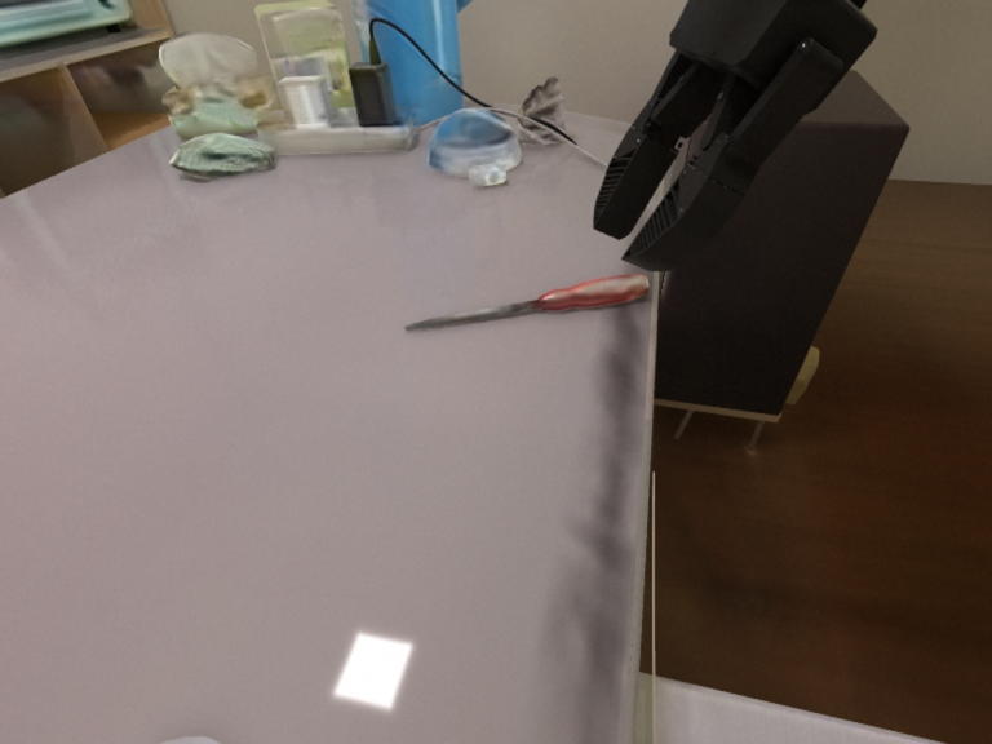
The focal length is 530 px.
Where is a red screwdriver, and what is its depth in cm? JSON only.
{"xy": [609, 289], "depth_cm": 37.0}
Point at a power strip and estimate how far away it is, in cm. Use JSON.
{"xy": [337, 131], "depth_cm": 62.9}
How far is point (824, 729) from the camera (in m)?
0.253
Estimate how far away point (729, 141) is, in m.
0.258
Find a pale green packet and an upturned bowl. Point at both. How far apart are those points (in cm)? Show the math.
Pale green packet: at (221, 163), depth ≈ 58.9 cm
Upturned bowl: at (452, 155), depth ≈ 56.6 cm
Offset in the image plane ≈ 26.1 cm
Depth offset = 58.9 − 56.6 = 2.3 cm
Straight-line distance = √(offset in the image plane² + depth offset²) = √(26.1² + 2.3²) = 26.2 cm
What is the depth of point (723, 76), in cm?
29.0
